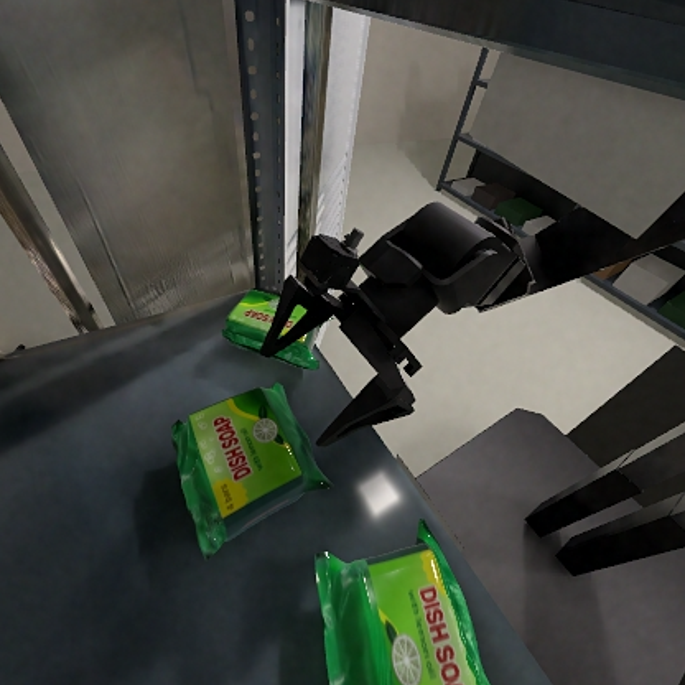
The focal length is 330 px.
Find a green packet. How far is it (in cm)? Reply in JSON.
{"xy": [246, 450], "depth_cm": 28.9}
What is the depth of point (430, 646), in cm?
21.8
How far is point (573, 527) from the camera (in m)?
0.896
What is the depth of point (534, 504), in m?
0.926
